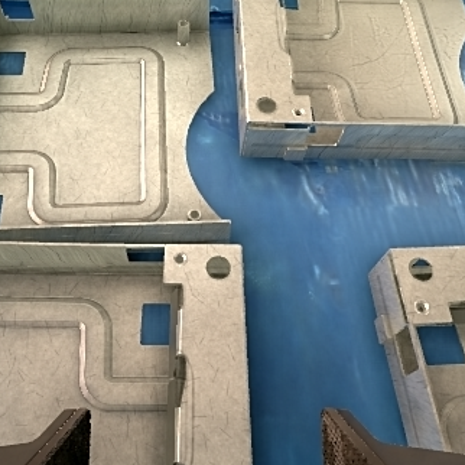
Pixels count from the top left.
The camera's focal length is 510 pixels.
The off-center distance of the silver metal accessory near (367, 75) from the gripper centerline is 7 centimetres right.
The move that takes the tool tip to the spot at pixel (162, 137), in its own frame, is 2 centimetres left, 9 centimetres up and 9 centimetres forward.
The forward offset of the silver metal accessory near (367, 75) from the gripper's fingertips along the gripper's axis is 10 centimetres.
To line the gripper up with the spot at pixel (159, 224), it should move 1 centimetre left and 5 centimetres up.
